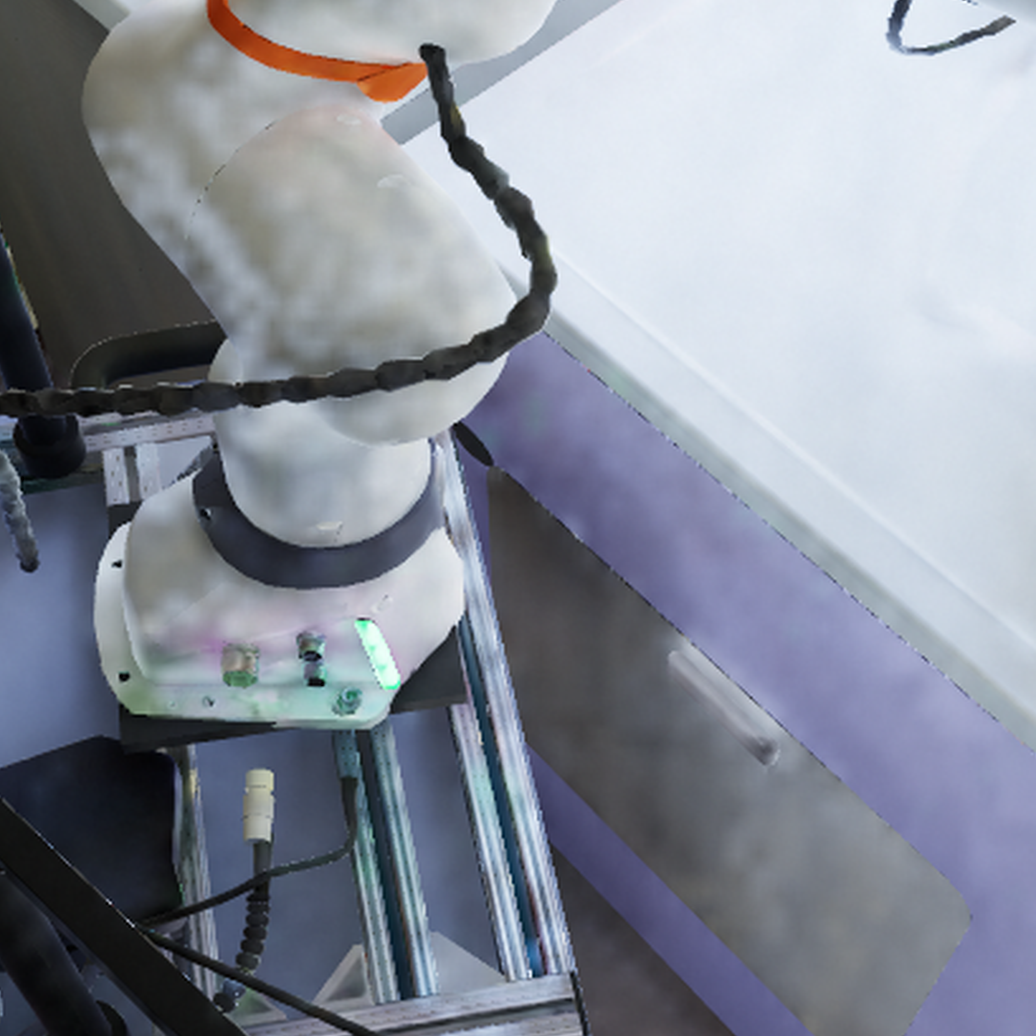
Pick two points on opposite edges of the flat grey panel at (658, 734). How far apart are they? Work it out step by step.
Actual size ≈ 50.0 cm
Edges: (491, 567), (924, 1000)
Size in the image = sqrt((924 - 491)^2 + (1000 - 567)^2) = 612 px
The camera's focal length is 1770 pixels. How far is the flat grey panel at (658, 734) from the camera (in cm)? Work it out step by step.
Depth = focal length * actual size / size in the image = 1770 * 50.0 / 612 = 144.6 cm
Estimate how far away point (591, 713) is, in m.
1.581
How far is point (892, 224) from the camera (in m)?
1.198
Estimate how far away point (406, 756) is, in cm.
113.0
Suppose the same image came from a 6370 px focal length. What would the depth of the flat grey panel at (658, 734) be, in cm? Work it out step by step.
Depth = focal length * actual size / size in the image = 6370 * 50.0 / 612 = 520.4 cm
